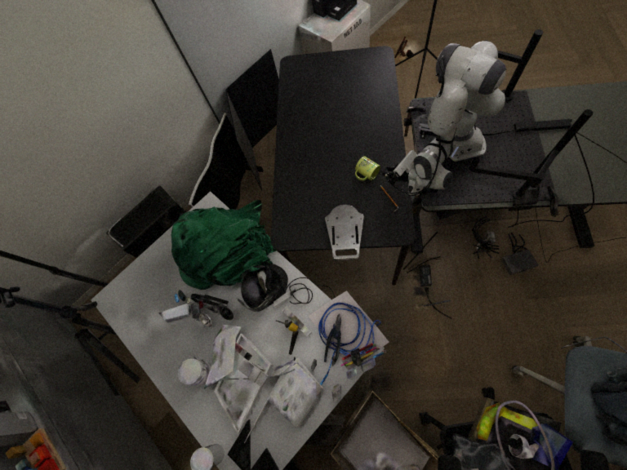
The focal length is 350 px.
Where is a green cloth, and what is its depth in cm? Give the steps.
Position in the image: (215, 236)
Opposite edges: (171, 253), (270, 239)
Apparent span = sqrt((270 - 171)**2 + (253 - 239)**2) = 100 px
Actual span ~ 44.8 cm
Depth = focal length * actual span / apparent span = 350 * 44.8 / 100 = 156.8 cm
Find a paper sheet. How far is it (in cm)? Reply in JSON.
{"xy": [352, 322], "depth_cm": 155.5}
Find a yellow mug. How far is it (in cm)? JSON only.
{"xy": [362, 166], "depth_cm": 174.3}
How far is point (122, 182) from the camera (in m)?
2.196
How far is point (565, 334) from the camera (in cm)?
210.4
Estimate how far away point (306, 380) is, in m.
1.431
